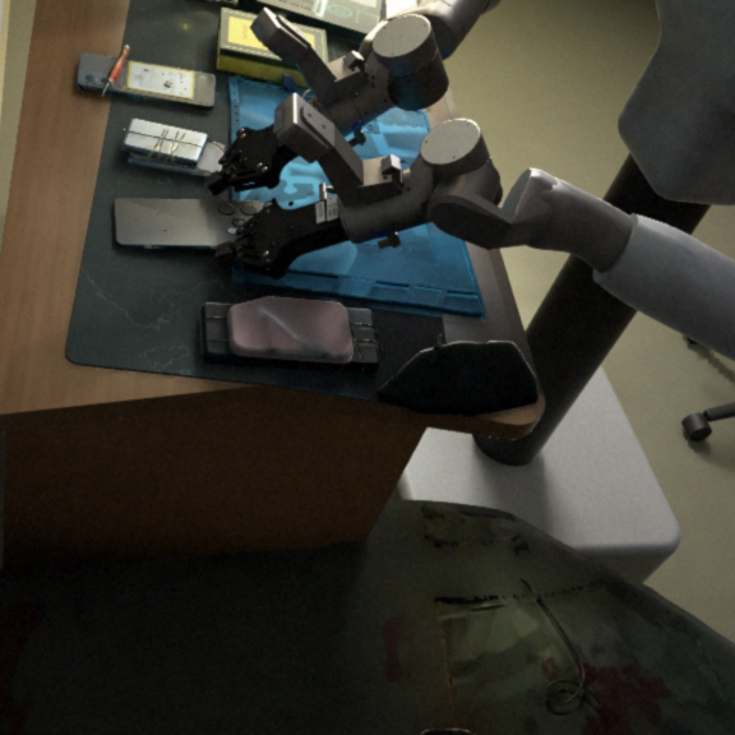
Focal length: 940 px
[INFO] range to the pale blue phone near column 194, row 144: 44 in.
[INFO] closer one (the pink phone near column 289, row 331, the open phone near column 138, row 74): The pink phone.
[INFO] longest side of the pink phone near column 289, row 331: 5 in.
